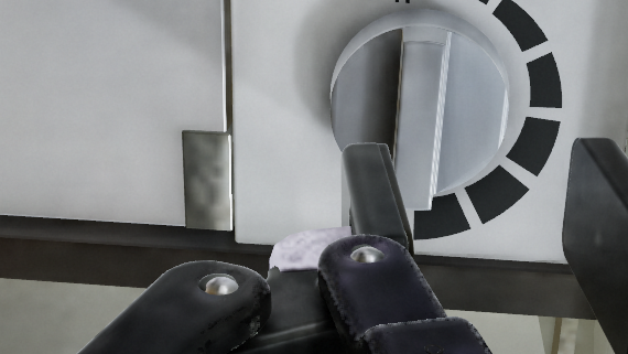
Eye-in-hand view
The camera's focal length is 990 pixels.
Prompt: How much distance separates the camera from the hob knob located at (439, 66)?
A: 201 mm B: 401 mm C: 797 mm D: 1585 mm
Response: A

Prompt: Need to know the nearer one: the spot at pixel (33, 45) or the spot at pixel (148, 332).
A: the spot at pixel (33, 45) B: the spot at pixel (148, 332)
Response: B

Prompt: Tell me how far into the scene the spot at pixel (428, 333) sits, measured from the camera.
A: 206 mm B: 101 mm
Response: B

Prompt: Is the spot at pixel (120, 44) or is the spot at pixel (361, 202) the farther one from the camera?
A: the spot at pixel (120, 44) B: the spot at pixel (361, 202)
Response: A

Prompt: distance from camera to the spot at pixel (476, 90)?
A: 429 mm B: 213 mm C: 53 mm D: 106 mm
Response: B

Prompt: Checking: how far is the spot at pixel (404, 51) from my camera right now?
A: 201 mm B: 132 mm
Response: A

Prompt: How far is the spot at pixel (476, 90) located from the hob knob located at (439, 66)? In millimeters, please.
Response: 15 mm

